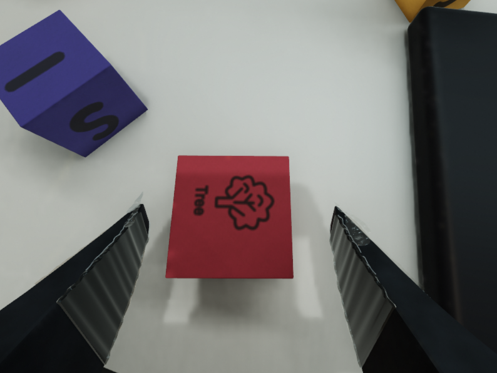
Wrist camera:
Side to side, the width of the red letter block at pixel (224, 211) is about 5 centimeters.
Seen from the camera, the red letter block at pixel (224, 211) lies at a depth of 11 centimeters.
